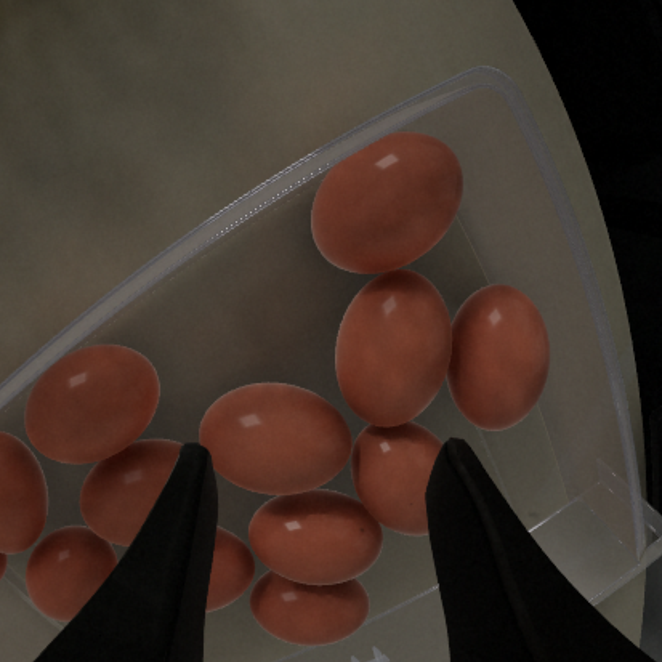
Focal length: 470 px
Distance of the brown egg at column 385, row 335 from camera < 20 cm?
Yes.
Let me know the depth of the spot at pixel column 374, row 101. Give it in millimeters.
171 mm.
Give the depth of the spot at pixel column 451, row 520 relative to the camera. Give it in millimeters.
93 mm.
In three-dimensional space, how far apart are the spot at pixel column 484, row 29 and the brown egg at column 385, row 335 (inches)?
5.5 in.
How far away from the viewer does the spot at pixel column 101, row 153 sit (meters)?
0.157 m.
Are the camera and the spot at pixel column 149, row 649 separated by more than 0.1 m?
No.
